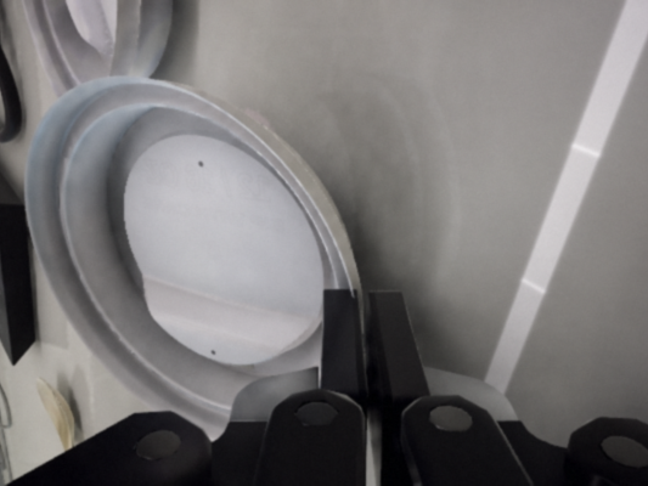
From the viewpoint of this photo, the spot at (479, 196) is 102 mm away.
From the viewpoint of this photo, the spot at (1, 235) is 330 mm away.
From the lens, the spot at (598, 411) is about 94 mm away.
